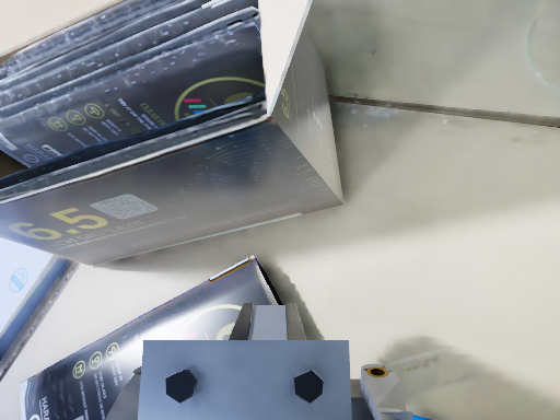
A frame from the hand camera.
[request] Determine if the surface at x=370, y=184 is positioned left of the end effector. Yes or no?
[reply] no
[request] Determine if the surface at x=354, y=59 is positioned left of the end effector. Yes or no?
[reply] no
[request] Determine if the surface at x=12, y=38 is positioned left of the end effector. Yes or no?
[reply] yes
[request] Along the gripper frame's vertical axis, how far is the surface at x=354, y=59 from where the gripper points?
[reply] 125 mm up
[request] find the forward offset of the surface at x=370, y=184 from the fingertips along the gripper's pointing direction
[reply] 59 mm
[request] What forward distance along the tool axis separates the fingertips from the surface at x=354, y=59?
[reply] 102 mm
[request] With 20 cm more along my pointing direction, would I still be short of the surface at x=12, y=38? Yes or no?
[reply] no
